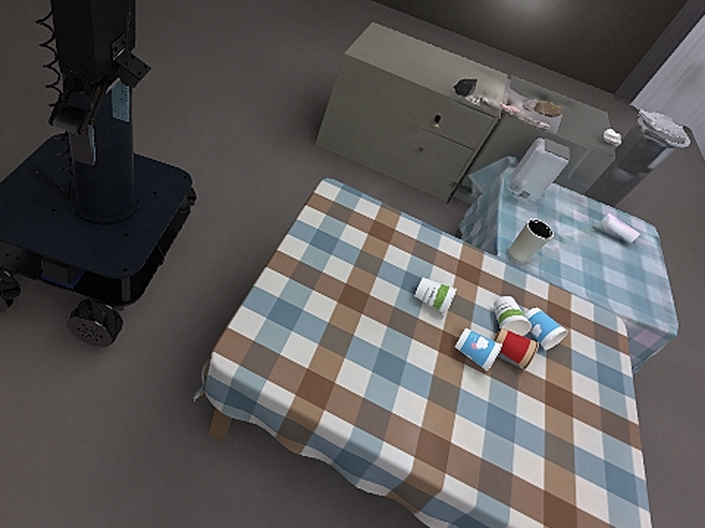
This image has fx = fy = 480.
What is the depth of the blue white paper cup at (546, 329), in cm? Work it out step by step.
Actual span: about 10.5 cm
Opposite edges: (528, 312), (559, 342)
Span in pixels = sqrt((559 - 528)^2 + (342 - 312)^2) = 43 px
Distance = focal length * actual span / span in pixels = 480 * 10.5 / 43 = 117.2 cm
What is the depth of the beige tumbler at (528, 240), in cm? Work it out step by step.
Actual span: about 14.4 cm
Opposite edges: (511, 257), (546, 223)
Span in pixels = sqrt((546 - 511)^2 + (257 - 223)^2) = 49 px
Distance = focal length * actual span / span in pixels = 480 * 14.4 / 49 = 141.1 cm
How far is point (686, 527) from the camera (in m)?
1.402
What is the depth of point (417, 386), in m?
1.036
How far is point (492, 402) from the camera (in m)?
1.047
